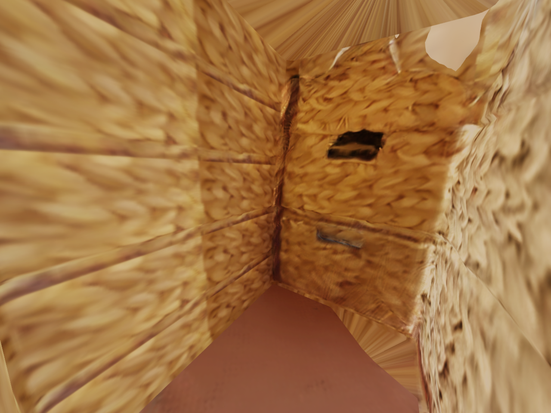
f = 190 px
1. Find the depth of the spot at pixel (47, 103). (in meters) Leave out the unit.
0.12
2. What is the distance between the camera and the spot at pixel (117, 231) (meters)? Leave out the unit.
0.16
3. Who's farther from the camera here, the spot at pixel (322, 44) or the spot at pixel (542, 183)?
spot at pixel (322, 44)
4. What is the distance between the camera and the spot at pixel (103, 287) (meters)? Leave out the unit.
0.16
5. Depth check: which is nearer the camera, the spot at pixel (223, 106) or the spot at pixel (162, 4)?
spot at pixel (162, 4)
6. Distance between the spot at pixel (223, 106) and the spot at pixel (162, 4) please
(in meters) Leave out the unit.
0.09
